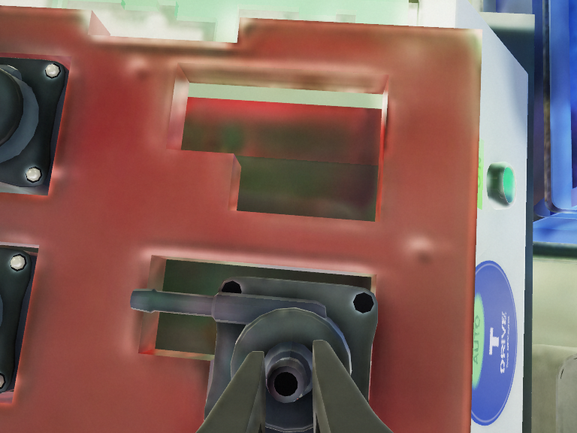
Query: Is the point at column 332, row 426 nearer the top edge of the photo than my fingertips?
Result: no
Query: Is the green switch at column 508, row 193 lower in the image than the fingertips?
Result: no
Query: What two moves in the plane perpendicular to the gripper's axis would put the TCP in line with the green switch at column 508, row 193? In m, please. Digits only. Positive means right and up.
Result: 0.132, -0.046
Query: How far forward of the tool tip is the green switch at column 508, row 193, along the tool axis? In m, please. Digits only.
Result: 0.192
